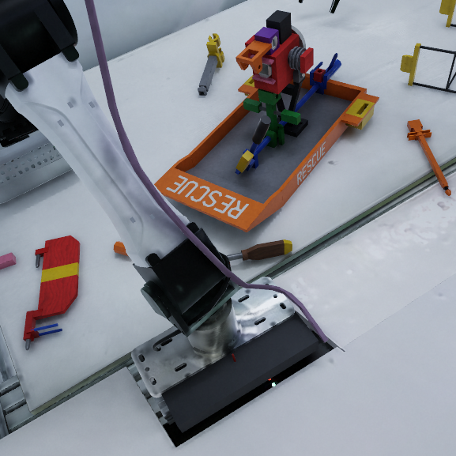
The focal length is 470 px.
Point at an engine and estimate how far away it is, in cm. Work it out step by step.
Location: (284, 50)
Edges: (252, 78), (300, 33)
Span in pixels = √((300 − 252)² + (78 − 33)²) = 66 px
True span ≈ 9.8 cm
Distance from the camera = focal length × true span / span in pixels = 470 × 9.8 / 66 = 69.8 cm
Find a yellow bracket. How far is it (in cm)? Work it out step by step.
Location: (217, 62)
Edges: (207, 91), (218, 35)
Span in pixels = √((218 − 207)² + (91 − 35)²) = 57 px
True span ≈ 11.7 cm
Distance from the camera = focal length × true span / span in pixels = 470 × 11.7 / 57 = 96.5 cm
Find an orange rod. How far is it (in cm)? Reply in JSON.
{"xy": [420, 134], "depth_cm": 77.7}
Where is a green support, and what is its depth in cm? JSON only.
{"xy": [272, 111], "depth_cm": 75.6}
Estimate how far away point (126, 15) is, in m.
1.087
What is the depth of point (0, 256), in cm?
72.8
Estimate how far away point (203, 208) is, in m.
0.694
